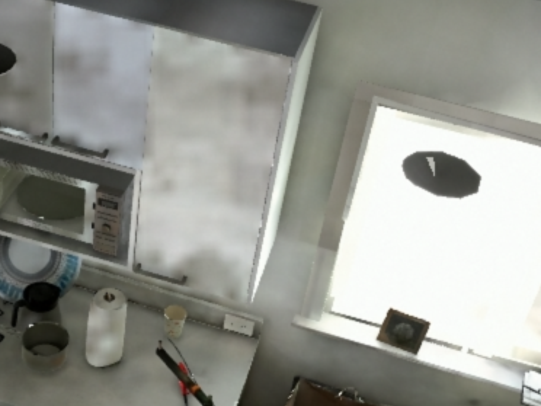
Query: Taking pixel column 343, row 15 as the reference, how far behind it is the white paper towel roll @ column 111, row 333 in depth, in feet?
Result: 1.6 ft
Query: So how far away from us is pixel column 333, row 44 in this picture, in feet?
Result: 9.4 ft
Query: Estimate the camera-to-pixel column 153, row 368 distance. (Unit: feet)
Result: 11.2 ft
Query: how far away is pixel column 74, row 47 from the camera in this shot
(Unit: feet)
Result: 8.6 ft
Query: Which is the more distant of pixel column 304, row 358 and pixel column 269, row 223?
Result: pixel column 304, row 358
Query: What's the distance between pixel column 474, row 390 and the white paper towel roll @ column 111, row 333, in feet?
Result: 4.6 ft
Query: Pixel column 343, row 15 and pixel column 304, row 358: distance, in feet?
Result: 4.8 ft
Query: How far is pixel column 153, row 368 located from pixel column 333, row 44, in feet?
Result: 4.5 ft
